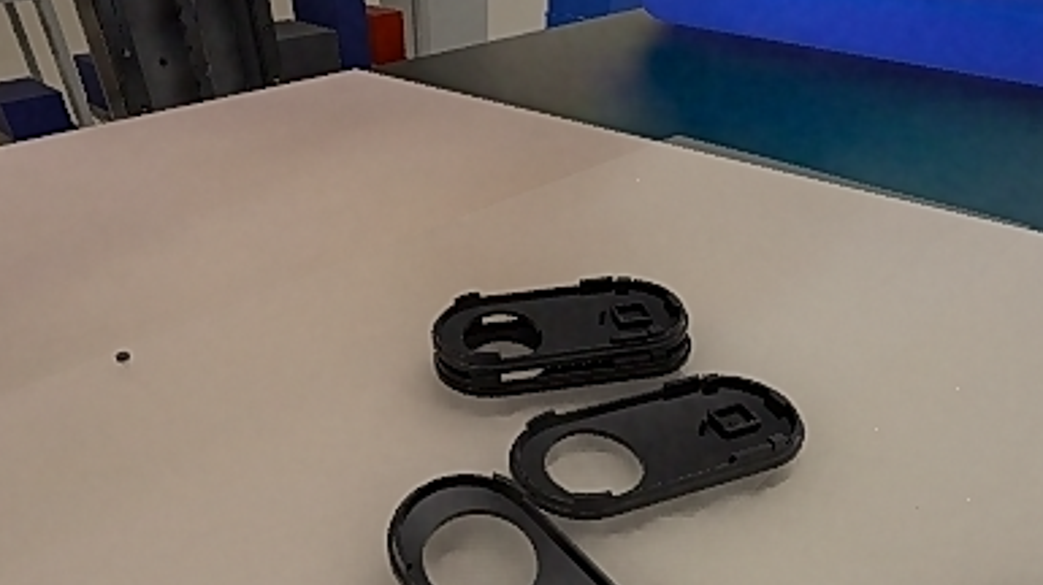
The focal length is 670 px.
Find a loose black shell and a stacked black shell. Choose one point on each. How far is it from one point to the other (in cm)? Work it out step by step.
Loose black shell: pixel (678, 442), depth ≈ 7.1 cm
Stacked black shell: pixel (589, 323), depth ≈ 8.6 cm
Difference across the image ≈ 1.5 cm
Depth difference = 8.6 - 7.1 = 1.5 cm
Straight-line distance = √(difference across the image² + depth difference²) = √(1.5² + 1.5²) = 2.1 cm
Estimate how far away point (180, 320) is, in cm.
9.9
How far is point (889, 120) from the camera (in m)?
0.169
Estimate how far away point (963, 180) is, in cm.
13.6
